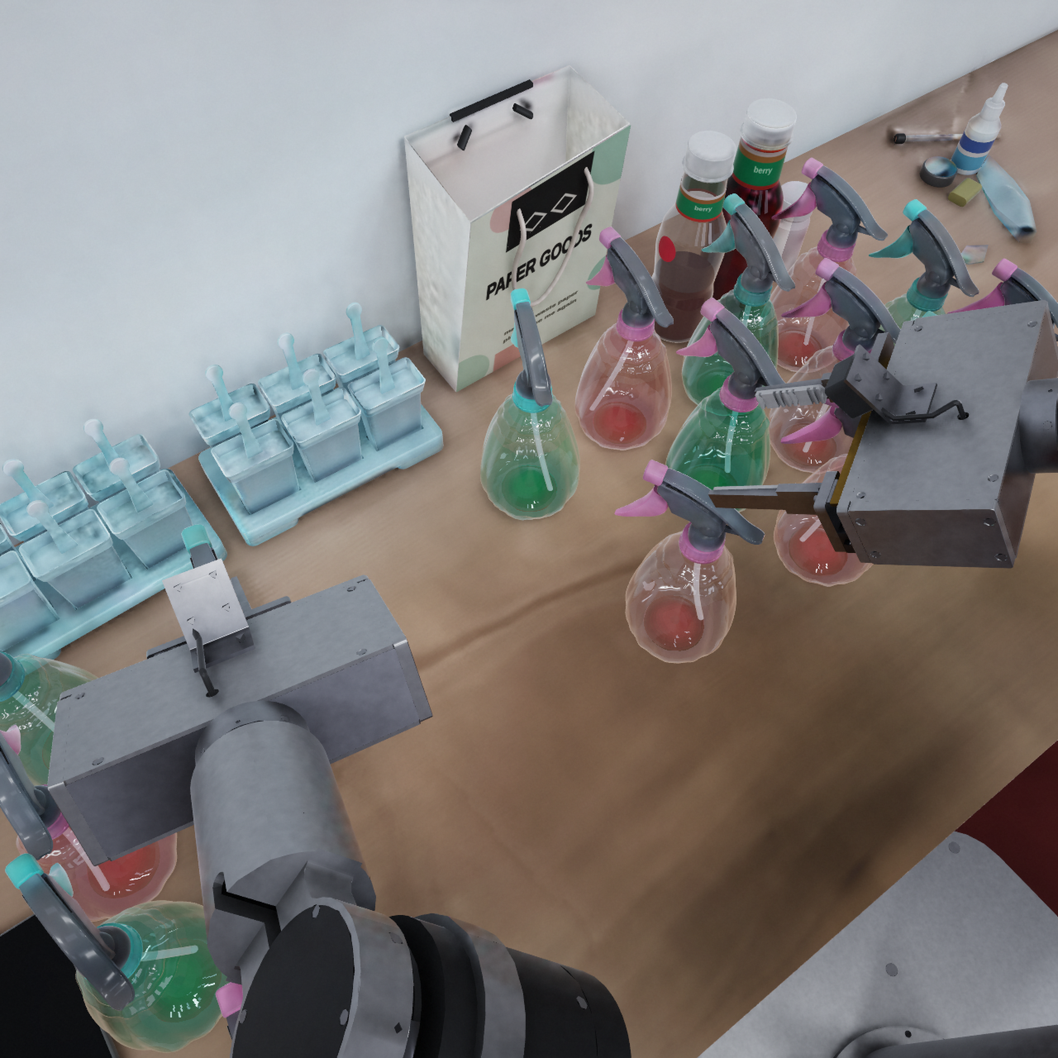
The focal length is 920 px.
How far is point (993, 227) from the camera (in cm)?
103.8
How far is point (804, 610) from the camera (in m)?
0.778
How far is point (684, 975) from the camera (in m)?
0.629
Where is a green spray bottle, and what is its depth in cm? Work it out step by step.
Pixel: (530, 443)
Endpoints: (482, 456), (580, 458)
Span in pixels = √((580 - 482)² + (458 - 456)²) = 98 px
True span ≈ 8.4 cm
Distance = focal length × true span / span in pixels = 920 × 8.4 / 98 = 78.9 cm
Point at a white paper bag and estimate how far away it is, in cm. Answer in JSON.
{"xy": [522, 220], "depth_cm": 71.9}
